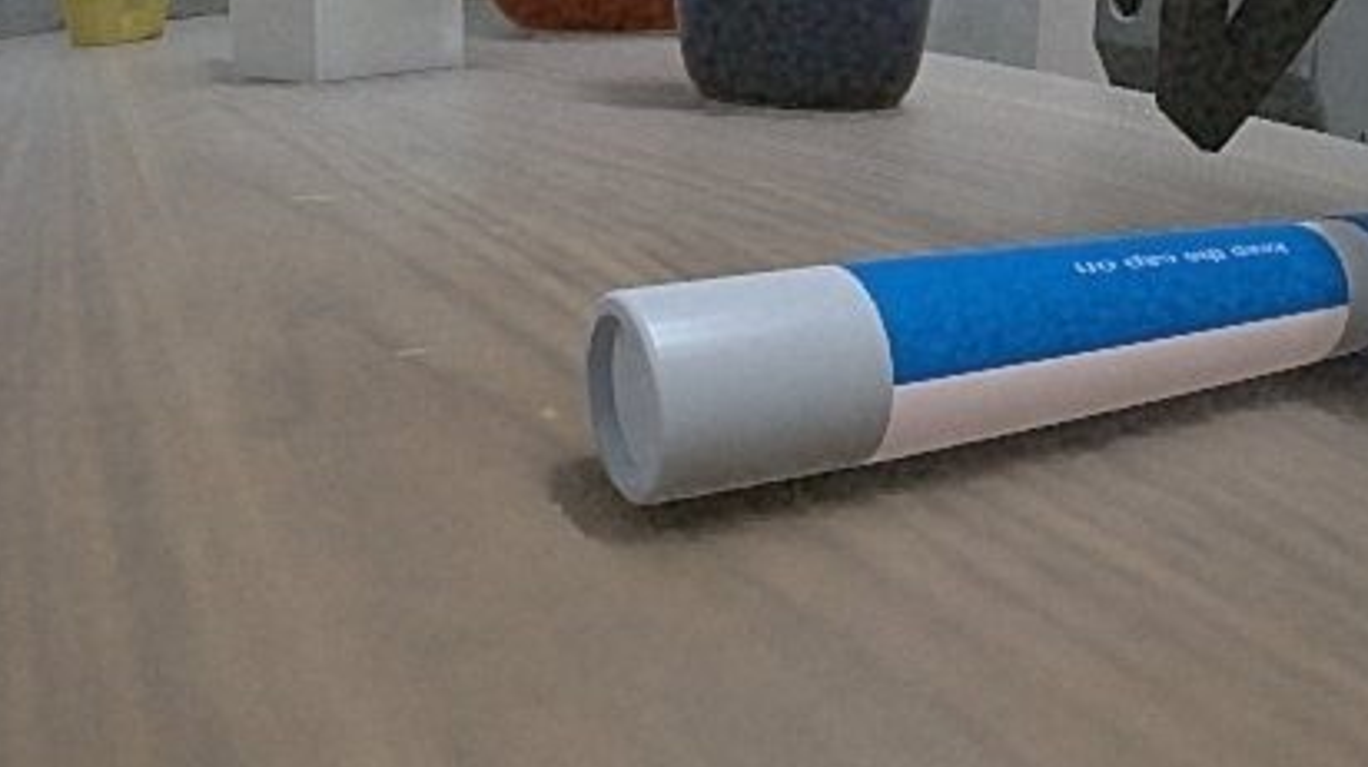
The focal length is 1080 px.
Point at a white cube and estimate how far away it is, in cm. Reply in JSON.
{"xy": [350, 18], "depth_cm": 35.2}
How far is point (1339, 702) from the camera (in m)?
0.059
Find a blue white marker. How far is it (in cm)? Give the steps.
Position in the image: (1130, 307)
Edge pixels: (977, 249), (1000, 434)
Apparent span = sqrt((1000 - 977)^2 + (434 - 249)^2) = 186 px
Actual span: about 1.6 cm
Distance = focal length * actual span / apparent span = 1080 * 1.6 / 186 = 9.3 cm
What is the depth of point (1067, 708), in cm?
6.1
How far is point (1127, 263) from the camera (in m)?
0.094
